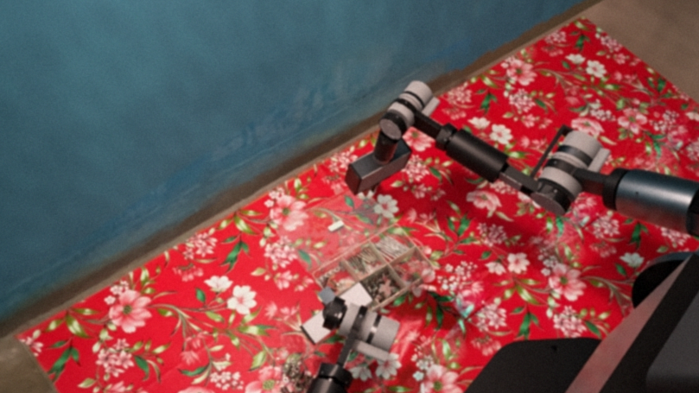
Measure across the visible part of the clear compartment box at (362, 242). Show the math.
True size ≈ 23.8 cm
Opposite edges: (314, 280), (392, 219)
Apparent size = √((392 − 314)² + (280 − 219)²) = 99 px
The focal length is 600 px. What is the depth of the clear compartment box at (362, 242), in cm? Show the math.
Depth = focal length × true size ÷ apparent size = 600 × 23.8 ÷ 99 = 144.2 cm
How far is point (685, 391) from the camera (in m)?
0.374
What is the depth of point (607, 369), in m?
0.587
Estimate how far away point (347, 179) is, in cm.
132.1
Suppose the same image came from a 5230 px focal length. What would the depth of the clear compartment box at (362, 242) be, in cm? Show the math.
Depth = focal length × true size ÷ apparent size = 5230 × 23.8 ÷ 99 = 1257.3 cm
